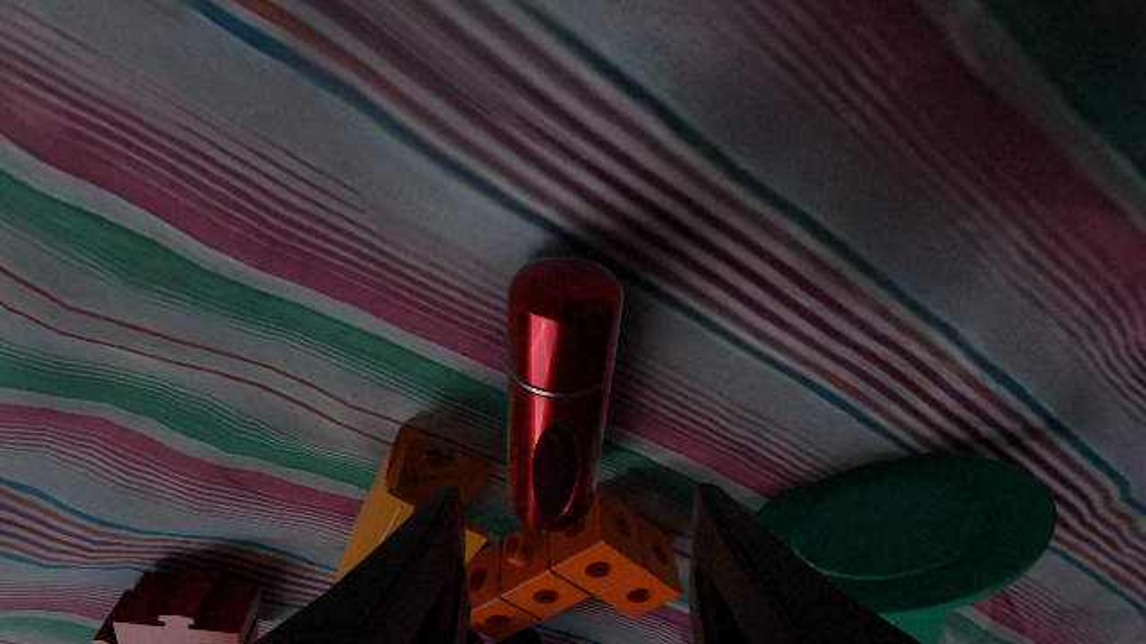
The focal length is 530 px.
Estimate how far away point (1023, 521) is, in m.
0.137
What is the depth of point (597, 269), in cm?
11.0
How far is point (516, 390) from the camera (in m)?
0.115
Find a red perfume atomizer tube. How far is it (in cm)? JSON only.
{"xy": [552, 346], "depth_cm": 10.3}
